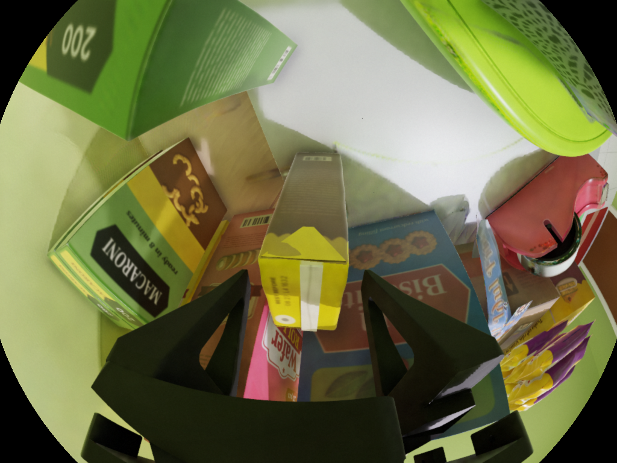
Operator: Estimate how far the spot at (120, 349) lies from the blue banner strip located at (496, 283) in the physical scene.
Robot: 260 millimetres
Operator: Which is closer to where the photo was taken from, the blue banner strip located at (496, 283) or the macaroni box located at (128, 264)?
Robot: the macaroni box
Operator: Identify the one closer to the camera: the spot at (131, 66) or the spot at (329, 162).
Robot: the spot at (131, 66)
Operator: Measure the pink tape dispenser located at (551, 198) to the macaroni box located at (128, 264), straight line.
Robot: 375 millimetres
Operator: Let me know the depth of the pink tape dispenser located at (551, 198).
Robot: 138 millimetres
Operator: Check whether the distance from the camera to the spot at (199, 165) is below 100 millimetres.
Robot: no
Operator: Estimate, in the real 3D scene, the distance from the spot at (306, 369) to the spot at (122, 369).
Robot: 130 millimetres
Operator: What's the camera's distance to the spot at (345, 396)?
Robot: 115 millimetres
